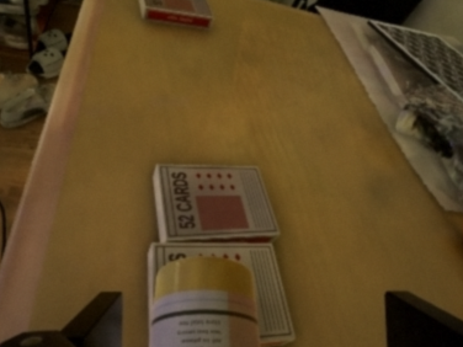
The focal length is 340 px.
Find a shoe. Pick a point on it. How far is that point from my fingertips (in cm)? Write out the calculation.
Where the fingertips would meet: pixel (250, 310), depth ≈ 12.5 cm
Shoe: pixel (14, 115), depth ≈ 115.4 cm
Ahead = object depth − fingertip depth = 115.4 − 12.5 = 102.9 cm
Right of the fingertips ≈ -67.9 cm
Down from the fingertips ≈ -19.9 cm
Total distance = √(ahead² + right² + down²) = √(102.9² + (-67.9)² + (-19.9)²) = 124.9 cm
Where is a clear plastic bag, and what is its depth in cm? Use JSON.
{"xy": [445, 122], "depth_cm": 39.2}
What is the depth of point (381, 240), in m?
0.315
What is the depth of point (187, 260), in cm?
17.6
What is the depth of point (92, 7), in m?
0.413
